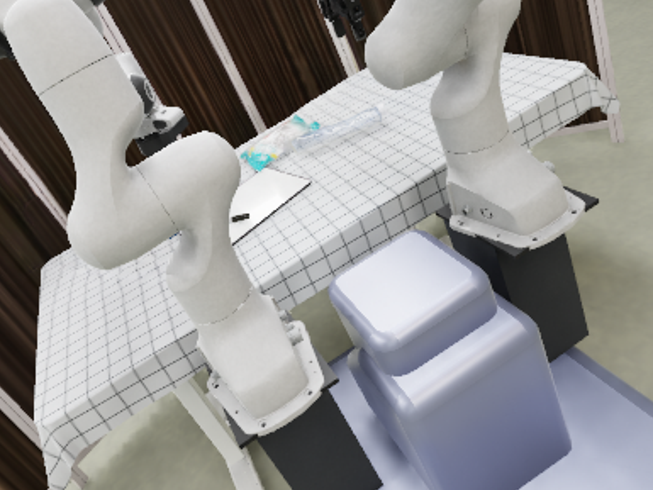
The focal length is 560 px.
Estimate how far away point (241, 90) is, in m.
2.167
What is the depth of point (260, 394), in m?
0.792
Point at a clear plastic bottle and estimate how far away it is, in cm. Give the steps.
Pixel: (309, 138)
Edge pixels: (291, 149), (381, 114)
Span in pixels = √((381 − 291)² + (149 − 114)²) = 97 px
Real span ≈ 24.7 cm
Distance from the camera = focal length × real span ÷ span in pixels = 560 × 24.7 ÷ 97 = 142.6 cm
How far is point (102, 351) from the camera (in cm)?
114.1
